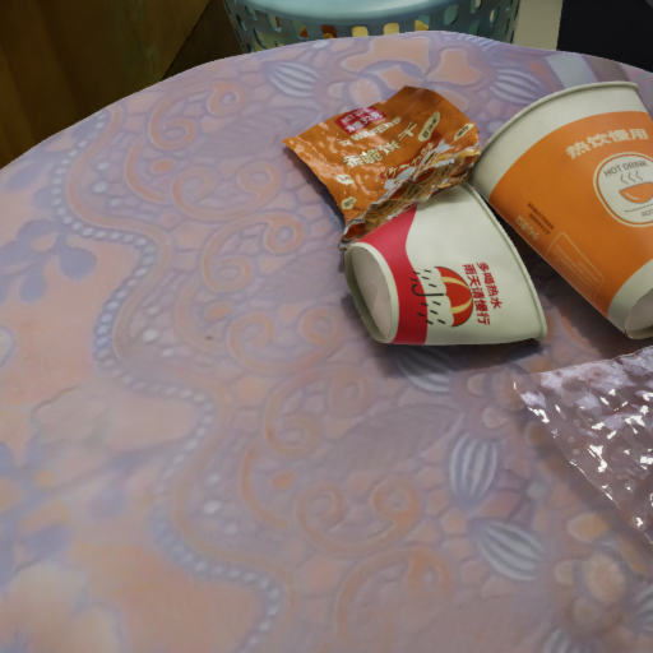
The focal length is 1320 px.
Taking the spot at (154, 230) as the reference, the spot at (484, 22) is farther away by 231 millimeters.
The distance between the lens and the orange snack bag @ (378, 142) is 734 millimeters.
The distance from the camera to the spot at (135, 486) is 632 millimeters.
